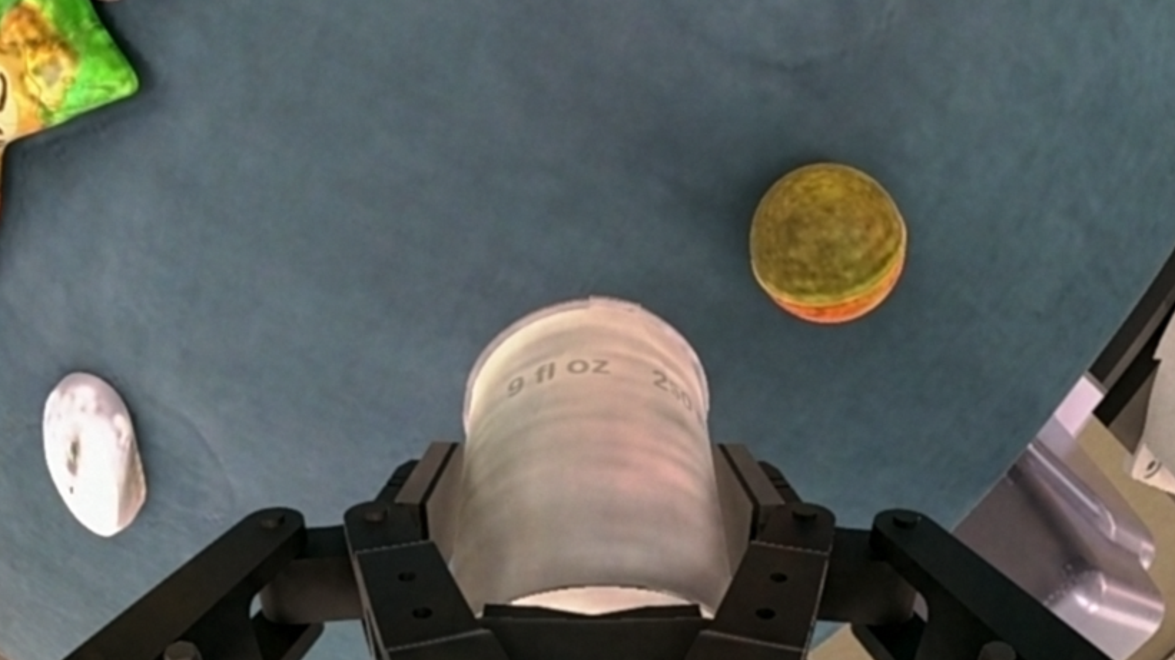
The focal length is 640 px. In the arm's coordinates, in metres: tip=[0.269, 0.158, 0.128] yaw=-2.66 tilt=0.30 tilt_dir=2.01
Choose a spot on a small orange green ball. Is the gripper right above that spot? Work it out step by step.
Small orange green ball: pixel (815, 224)
Spot straight below the gripper: (588, 301)
Error right in the image: about 0.067 m
Error up in the image: about 0.048 m
Image right, in the arm's axes = (cos(yaw), sin(yaw)) = (cos(-2.66), sin(-2.66)) = (-0.886, -0.463)
Image up, in the arm's axes = (-sin(yaw), cos(yaw)) = (0.463, -0.886)
Move = error right * image right + error up * image up = 0.067 * (-0.886, -0.463) + 0.048 * (0.463, -0.886) = (-0.037, -0.074) m
New position = tip + move = (0.269, 0.158) + (-0.037, -0.074) = (0.232, 0.084) m
Distance to move = sqrt((-0.037)^2 + (-0.074)^2) = 0.083 m
Lined up (within 0.02 m)? 0.083 >= 0.02, so no
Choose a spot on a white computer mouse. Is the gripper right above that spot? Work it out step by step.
White computer mouse: pixel (106, 498)
Spot straight below the gripper: (588, 301)
Error right in the image: about -0.254 m
Error up in the image: about -0.101 m
Image right, in the arm's axes = (cos(yaw), sin(yaw)) = (cos(-2.66), sin(-2.66)) = (-0.886, -0.463)
Image up, in the arm's axes = (-sin(yaw), cos(yaw)) = (0.463, -0.886)
Move = error right * image right + error up * image up = -0.254 * (-0.886, -0.463) + (-0.101) * (0.463, -0.886) = (0.178, 0.207) m
New position = tip + move = (0.269, 0.158) + (0.178, 0.207) = (0.447, 0.365) m
Distance to move = sqrt(0.178^2 + 0.207^2) = 0.273 m
Lined up (within 0.02 m)? 0.273 >= 0.02, so no
